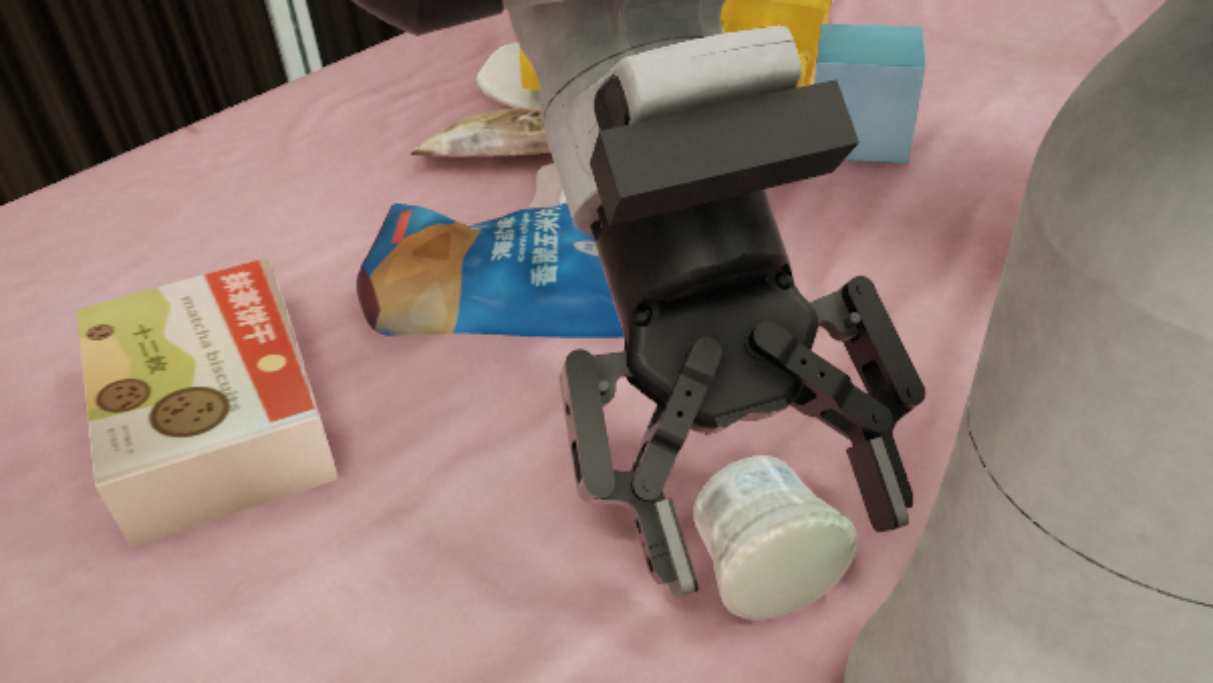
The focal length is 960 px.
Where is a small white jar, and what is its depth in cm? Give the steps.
Position in the image: (825, 547)
Edge pixels: (751, 457), (803, 608)
Apparent size = √((803 - 751)² + (608 - 457)²) = 160 px
Real size ≈ 6.6 cm
Distance = focal length × real size / apparent size = 960 × 6.6 / 160 = 39.6 cm
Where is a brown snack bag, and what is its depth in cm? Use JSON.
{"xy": [500, 140], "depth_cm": 68.7}
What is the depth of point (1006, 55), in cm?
79.6
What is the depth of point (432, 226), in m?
0.57
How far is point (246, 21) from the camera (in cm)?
123.8
